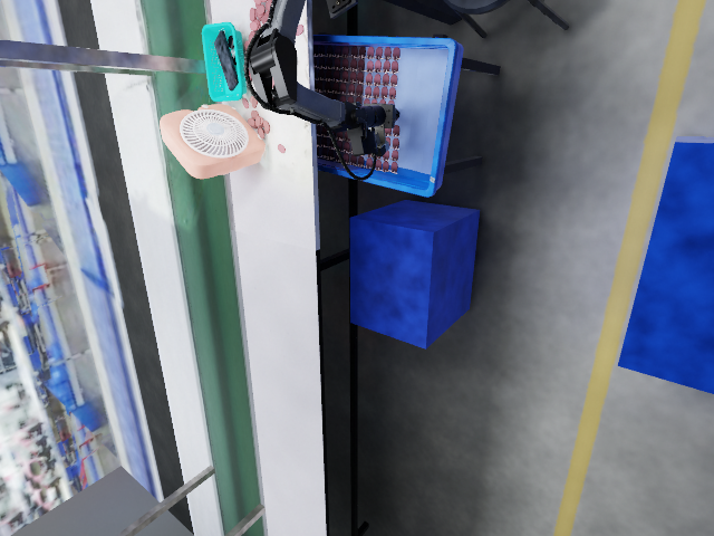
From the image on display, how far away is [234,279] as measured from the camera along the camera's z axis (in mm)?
1688

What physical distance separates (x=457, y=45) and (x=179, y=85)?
1039 millimetres

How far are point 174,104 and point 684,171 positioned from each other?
5.455ft

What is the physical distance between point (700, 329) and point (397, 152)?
0.99m

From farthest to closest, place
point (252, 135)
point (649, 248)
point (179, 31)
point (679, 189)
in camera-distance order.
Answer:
1. point (179, 31)
2. point (252, 135)
3. point (649, 248)
4. point (679, 189)

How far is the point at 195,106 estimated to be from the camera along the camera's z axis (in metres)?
1.52

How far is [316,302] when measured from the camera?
1.44 m

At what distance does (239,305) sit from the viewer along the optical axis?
1722 millimetres

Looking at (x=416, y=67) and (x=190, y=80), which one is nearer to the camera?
(x=416, y=67)

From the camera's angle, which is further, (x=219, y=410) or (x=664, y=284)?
(x=219, y=410)

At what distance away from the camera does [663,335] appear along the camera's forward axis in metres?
1.20

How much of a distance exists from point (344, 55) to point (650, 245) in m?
1.07

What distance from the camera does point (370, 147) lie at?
3.722 feet

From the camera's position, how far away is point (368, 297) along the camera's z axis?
1.69 m

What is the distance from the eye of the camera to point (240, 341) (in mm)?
1795

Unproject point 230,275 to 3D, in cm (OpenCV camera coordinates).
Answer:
(-51.5, 2.9, 169.8)

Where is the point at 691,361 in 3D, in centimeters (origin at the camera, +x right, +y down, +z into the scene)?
(93.9, 26.2, 117.4)

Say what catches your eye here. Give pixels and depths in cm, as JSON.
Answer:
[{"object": "peach-pink fan", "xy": [218, 152], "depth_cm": 126.5}, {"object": "green conveyor belt", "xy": [227, 381], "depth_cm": 196.3}, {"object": "blue plastic tray", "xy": [454, 63], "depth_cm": 107.6}]
